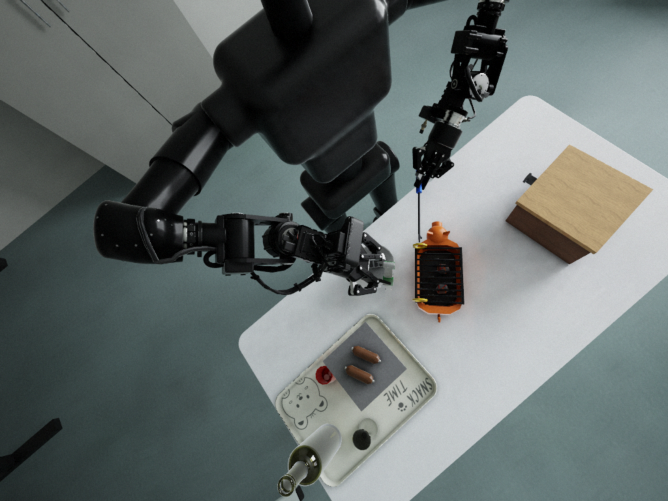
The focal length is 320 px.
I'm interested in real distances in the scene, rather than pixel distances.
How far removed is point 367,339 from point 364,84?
21.94 inches

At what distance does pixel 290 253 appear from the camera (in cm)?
55.5

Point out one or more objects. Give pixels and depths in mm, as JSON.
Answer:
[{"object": "cabinet", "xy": [578, 212], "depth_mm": 745}, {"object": "pig-shaped grill", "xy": [438, 235], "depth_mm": 858}, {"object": "wine bottle", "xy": [299, 467], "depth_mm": 589}]

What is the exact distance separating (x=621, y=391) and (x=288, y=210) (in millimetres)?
1785

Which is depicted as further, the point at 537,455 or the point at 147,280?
the point at 147,280

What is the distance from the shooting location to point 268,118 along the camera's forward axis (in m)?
0.57

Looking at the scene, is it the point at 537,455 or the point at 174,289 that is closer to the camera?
the point at 537,455

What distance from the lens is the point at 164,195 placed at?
0.50m

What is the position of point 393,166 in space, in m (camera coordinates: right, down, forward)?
(0.200, -0.286, 1.085)

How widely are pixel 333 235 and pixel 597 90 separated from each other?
2020mm

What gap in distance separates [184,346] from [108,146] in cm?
123.8

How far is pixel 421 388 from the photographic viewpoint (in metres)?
0.82

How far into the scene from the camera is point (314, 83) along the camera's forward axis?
1.850ft

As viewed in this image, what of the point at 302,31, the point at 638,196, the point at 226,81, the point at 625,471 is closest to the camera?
the point at 302,31

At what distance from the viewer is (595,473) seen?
126.4cm

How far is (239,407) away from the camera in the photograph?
1.65 m

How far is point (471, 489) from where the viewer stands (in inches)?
52.56

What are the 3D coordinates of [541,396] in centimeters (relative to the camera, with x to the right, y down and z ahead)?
(89.3, 62.6, 137.7)
